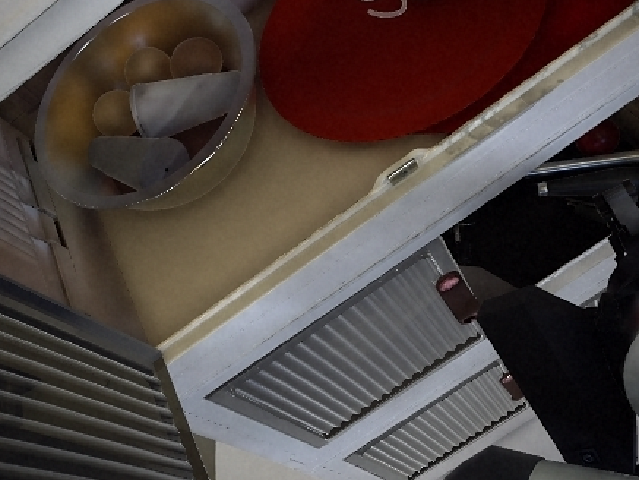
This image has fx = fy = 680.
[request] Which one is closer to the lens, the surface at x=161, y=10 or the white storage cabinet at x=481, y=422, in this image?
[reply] surface at x=161, y=10
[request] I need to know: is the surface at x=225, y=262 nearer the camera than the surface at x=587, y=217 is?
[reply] Yes.
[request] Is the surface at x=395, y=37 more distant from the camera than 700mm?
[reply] No.
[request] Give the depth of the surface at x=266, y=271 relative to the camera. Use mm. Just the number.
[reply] 408
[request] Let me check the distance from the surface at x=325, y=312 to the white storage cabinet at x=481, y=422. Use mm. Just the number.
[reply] 443
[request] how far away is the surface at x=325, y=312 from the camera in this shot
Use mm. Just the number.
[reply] 453
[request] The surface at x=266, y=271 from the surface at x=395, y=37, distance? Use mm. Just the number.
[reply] 208
